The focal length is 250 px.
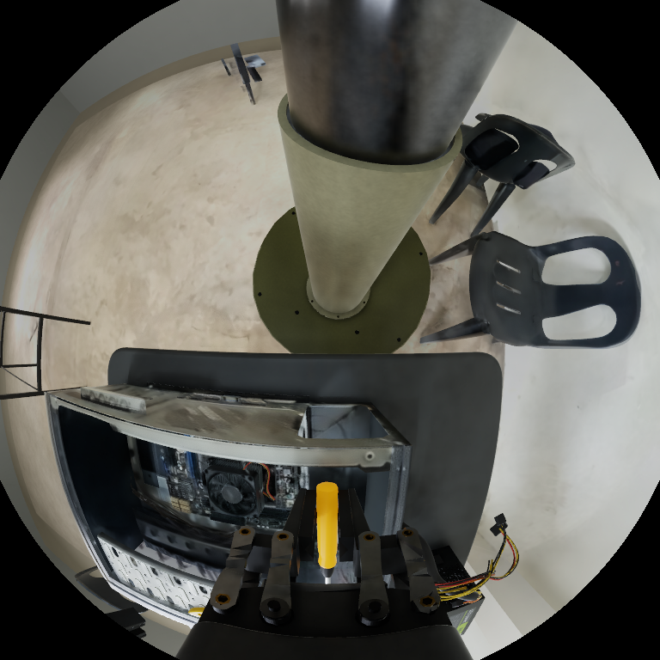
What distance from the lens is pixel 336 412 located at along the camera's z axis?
32.4 cm

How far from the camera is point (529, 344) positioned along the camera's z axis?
0.661 meters

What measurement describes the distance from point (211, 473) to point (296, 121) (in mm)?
383

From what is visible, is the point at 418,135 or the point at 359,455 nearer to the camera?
the point at 418,135

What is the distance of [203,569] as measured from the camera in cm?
24.6

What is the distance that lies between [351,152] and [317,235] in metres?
0.139

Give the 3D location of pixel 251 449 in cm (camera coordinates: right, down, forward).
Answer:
(-5.7, 8.8, 16.2)

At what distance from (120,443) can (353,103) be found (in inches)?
20.75

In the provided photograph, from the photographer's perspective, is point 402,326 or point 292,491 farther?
point 402,326

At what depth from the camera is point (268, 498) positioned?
0.969ft

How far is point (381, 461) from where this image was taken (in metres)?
0.163

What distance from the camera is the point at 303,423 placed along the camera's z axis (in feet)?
1.048

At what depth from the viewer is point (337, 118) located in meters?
0.110

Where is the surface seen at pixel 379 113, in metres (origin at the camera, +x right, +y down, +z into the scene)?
(0.027, -0.118, 0.098)

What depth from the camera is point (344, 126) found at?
0.377ft

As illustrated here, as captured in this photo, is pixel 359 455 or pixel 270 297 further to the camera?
pixel 270 297
